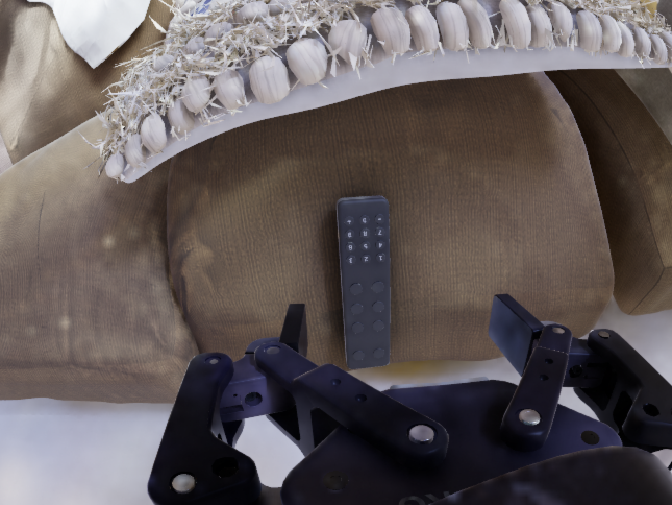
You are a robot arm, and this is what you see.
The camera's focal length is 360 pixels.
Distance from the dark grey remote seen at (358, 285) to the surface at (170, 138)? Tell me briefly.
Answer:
~7.8 in
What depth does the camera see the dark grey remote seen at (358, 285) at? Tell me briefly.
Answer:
Depth: 12.6 in.
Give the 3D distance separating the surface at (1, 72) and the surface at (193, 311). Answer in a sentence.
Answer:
They're about 27.3 in apart.
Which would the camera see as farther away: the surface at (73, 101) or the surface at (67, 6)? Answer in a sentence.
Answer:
The surface at (73, 101) is more distant.
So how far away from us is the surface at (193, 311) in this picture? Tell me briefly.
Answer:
Looks like 13.7 in.
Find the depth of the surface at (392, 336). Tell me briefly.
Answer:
Estimated at 14.7 in.
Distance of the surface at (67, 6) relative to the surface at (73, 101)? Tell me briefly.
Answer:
roughly 7.4 in
